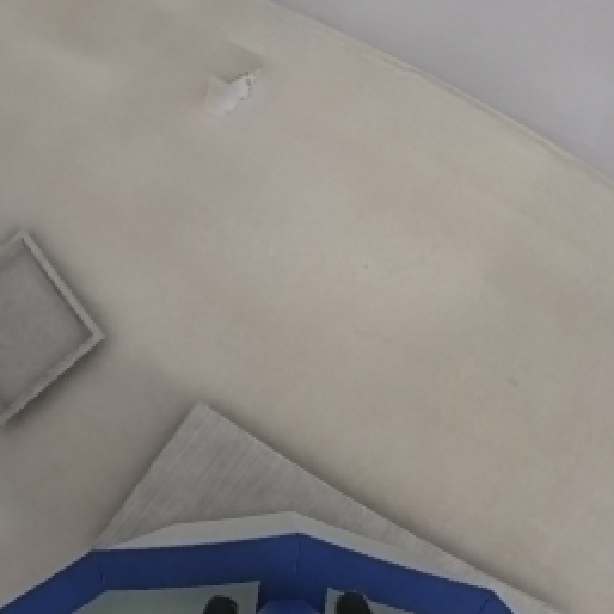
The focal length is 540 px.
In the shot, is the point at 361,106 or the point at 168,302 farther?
the point at 361,106

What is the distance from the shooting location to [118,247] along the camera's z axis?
0.925ft

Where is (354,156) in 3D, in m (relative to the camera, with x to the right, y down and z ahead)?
(0.028, -0.087, 0.307)

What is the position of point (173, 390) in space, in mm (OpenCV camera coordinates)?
(-65, 42, 260)

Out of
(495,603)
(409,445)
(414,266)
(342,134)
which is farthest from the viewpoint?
(342,134)

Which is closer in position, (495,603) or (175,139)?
(495,603)

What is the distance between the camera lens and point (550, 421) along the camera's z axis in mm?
262

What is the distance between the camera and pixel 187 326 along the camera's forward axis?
0.270 metres

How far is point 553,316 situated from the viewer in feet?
0.920

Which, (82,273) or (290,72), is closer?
(82,273)

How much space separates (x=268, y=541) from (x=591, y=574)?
0.214 meters

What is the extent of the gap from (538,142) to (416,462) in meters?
0.214

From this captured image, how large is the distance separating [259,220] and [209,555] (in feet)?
0.664

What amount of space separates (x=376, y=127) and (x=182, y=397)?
0.193m

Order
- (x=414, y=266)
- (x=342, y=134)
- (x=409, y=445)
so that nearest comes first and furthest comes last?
(x=409, y=445)
(x=414, y=266)
(x=342, y=134)

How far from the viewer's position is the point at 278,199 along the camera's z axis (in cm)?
29.6

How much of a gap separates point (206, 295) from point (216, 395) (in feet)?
0.172

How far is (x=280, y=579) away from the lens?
0.385 feet

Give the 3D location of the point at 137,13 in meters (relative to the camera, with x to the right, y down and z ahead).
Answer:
(-0.124, -0.213, 0.341)

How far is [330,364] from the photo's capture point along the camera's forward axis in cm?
26.8

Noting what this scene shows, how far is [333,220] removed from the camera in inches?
11.53

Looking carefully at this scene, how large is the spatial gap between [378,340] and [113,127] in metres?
0.204

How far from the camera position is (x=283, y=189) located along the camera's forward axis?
0.298m
